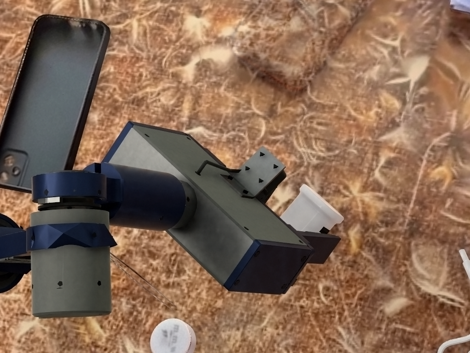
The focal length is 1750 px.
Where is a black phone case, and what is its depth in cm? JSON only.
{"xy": [53, 109], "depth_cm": 161.1}
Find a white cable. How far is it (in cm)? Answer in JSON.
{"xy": [466, 339], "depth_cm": 140.1}
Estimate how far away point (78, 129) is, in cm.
159.6
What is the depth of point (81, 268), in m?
1.165
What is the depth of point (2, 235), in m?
1.254
